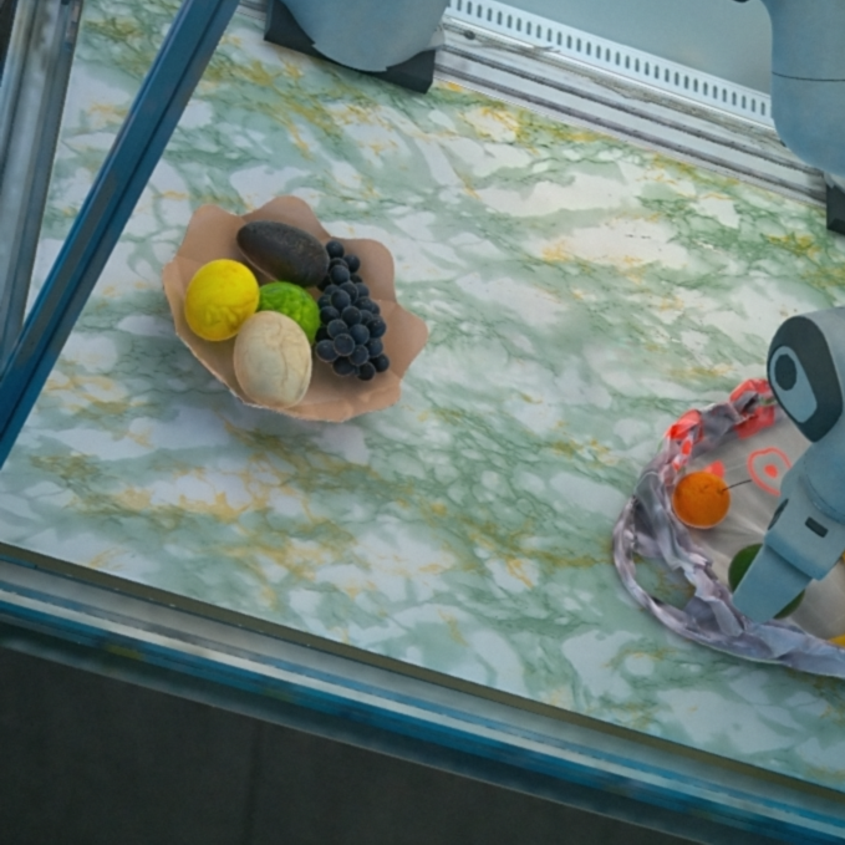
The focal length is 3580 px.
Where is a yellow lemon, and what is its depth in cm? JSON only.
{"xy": [229, 281], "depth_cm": 313.9}
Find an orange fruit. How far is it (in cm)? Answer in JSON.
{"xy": [703, 497], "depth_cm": 327.4}
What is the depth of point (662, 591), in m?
3.25
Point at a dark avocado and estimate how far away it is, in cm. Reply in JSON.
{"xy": [295, 253], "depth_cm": 320.1}
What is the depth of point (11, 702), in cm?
382.5
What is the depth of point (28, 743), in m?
3.80
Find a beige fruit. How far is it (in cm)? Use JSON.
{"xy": [273, 352], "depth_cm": 311.5}
